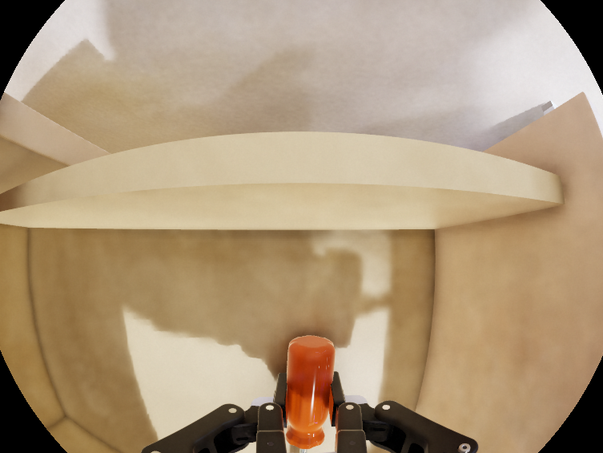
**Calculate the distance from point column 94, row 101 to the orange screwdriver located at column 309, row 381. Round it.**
13 inches

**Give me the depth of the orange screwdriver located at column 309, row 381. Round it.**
4 inches

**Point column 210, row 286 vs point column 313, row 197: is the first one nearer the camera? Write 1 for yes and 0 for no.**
0

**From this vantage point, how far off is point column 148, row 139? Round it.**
10 inches

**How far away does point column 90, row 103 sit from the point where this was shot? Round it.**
6 inches

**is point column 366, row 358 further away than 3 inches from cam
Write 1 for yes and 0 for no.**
1

